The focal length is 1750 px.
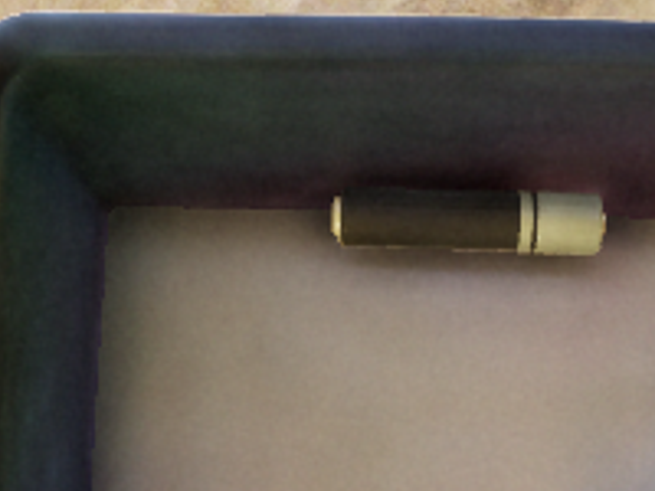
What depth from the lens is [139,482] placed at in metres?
0.285

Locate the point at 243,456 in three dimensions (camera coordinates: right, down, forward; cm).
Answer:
(-1.4, 3.5, 28.6)

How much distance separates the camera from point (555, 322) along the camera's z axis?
292 mm

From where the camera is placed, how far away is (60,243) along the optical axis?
10.82 inches

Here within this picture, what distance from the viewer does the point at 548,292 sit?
293 mm

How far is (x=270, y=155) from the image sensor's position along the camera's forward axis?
0.917 ft

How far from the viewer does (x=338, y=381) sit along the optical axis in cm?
28.9

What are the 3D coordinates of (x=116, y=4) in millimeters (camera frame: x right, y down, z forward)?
(-37, -42, 309)

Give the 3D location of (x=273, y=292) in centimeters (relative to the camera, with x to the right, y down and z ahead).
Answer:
(-0.9, 0.8, 29.2)

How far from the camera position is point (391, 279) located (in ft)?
0.961

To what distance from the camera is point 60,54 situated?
0.255m

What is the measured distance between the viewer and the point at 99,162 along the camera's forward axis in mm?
282
